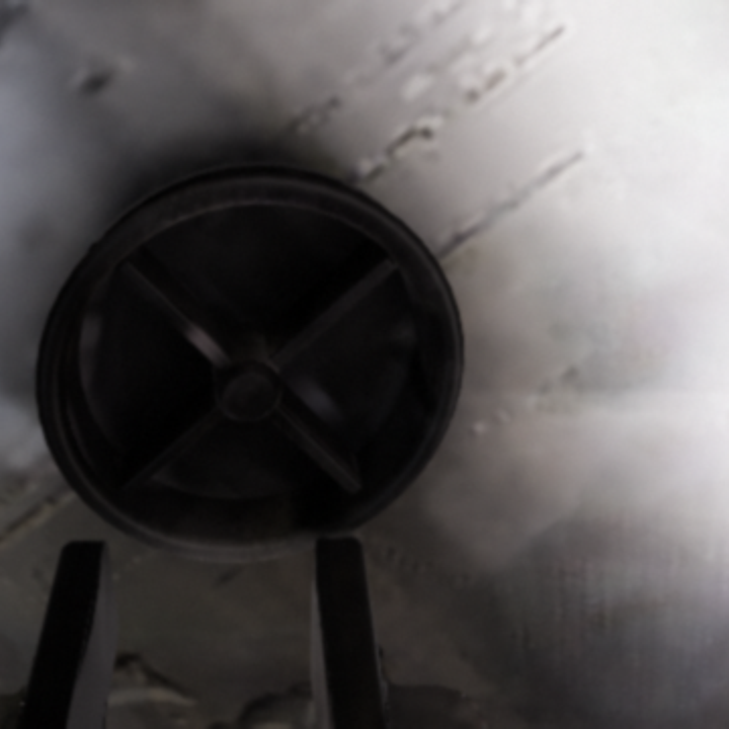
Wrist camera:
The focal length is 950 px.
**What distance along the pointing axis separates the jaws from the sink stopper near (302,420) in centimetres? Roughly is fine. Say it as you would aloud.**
five centimetres

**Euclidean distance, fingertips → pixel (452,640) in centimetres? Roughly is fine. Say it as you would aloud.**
fourteen centimetres

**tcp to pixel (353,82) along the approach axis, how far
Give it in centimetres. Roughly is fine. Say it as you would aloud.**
eight centimetres

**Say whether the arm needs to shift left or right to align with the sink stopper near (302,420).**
right

